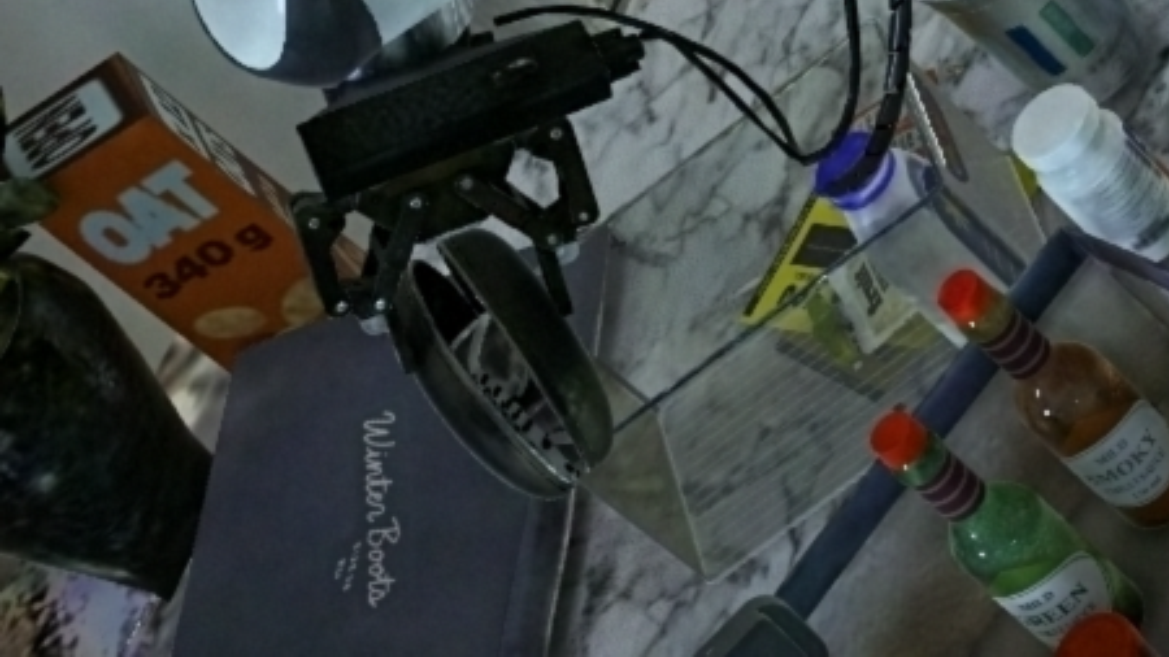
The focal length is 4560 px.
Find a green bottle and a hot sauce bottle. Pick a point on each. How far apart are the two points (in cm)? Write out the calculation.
Green bottle: pixel (980, 533), depth ≈ 210.5 cm
Hot sauce bottle: pixel (1139, 437), depth ≈ 215.6 cm
Difference across the image ≈ 8.9 cm
Depth difference = 215.6 - 210.5 = 5.1 cm
Total distance = √(difference across the image² + depth difference²) = √(8.9² + 5.1²) = 10.3 cm
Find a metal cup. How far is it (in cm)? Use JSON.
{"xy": [1076, 32], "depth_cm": 237.9}
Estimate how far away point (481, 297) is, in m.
2.230
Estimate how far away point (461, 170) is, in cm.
218.7
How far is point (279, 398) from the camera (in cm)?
268.6
